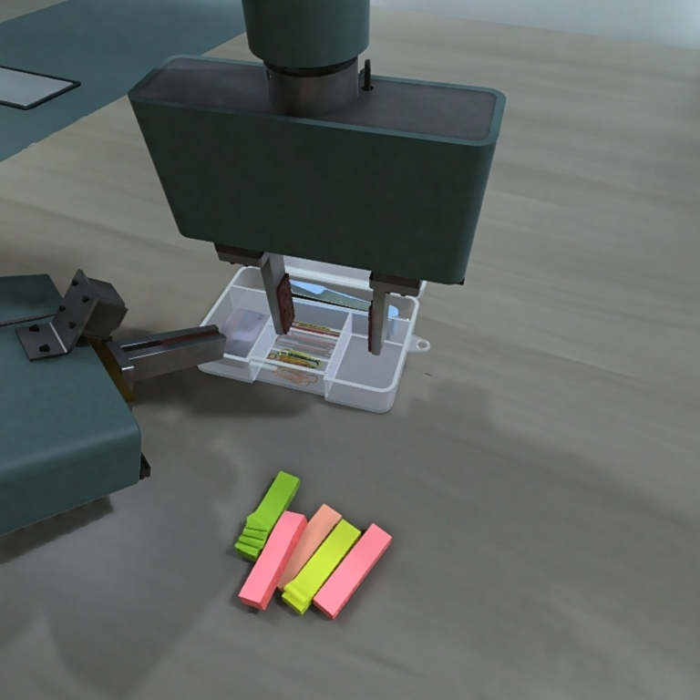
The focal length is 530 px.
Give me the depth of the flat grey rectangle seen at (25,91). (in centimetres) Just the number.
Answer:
70.3
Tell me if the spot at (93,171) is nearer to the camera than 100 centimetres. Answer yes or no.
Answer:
Yes
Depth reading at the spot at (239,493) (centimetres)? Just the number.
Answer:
30.8
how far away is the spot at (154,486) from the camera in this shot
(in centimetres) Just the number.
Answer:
31.1
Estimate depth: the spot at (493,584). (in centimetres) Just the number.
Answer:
27.5
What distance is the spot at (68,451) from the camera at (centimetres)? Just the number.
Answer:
22.7
